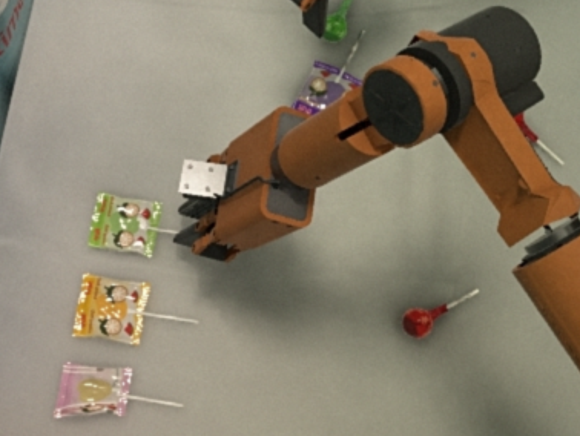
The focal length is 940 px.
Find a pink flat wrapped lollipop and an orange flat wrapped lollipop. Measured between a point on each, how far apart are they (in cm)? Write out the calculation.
Pink flat wrapped lollipop: pixel (94, 384), depth: about 82.4 cm
Orange flat wrapped lollipop: pixel (97, 317), depth: about 84.1 cm
Gap in the image plane: about 5.7 cm
Depth gap = 84.1 - 82.4 = 1.7 cm
Total distance = sqrt(gap in the image plane^2 + depth gap^2) = sqrt(5.7^2 + 1.7^2) = 5.9 cm
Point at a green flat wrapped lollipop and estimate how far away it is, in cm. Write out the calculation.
Pixel: (125, 220)
Edges: (130, 251), (139, 199)
Span in pixels = sqrt((139 - 130)^2 + (251 - 199)^2) = 53 px
Physical span: about 5.0 cm
Depth = focal length * physical span / span in pixels = 940 * 5.0 / 53 = 88.7 cm
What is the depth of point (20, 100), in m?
0.916
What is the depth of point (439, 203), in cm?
87.1
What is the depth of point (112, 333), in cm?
83.5
